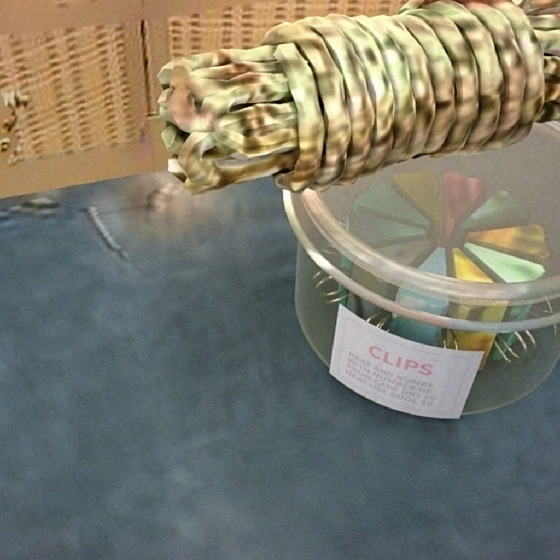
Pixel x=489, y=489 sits 0.221 m from the camera.
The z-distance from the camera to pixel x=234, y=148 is 0.186 m.
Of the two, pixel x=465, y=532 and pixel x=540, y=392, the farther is pixel x=540, y=392.
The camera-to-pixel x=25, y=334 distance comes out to 0.253 m.
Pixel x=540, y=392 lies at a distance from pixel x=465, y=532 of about 0.057 m.
